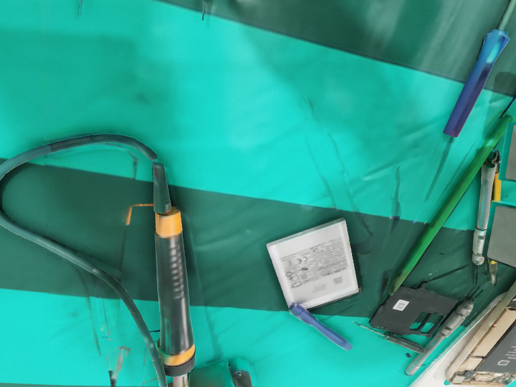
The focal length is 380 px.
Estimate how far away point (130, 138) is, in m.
0.196
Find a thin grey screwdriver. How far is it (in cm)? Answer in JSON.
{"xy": [404, 343], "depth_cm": 30.9}
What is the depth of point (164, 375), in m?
0.239
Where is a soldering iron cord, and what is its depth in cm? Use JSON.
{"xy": [10, 226], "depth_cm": 20.9}
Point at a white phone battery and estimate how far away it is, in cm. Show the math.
Location: (298, 268)
Edge pixels: (278, 280), (351, 254)
Size in pixels = sqrt((351 - 278)^2 + (280 - 254)^2) = 77 px
Physical size: about 5.2 cm
Depth = focal length * physical size / size in pixels = 380 * 5.2 / 77 = 25.7 cm
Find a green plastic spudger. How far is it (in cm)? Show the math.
Location: (474, 164)
Edge pixels: (389, 293), (509, 115)
Size in pixels = sqrt((509 - 389)^2 + (293 - 115)^2) = 215 px
Physical size: about 14.1 cm
Depth = focal length * physical size / size in pixels = 380 * 14.1 / 215 = 24.9 cm
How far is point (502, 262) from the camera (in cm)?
17.8
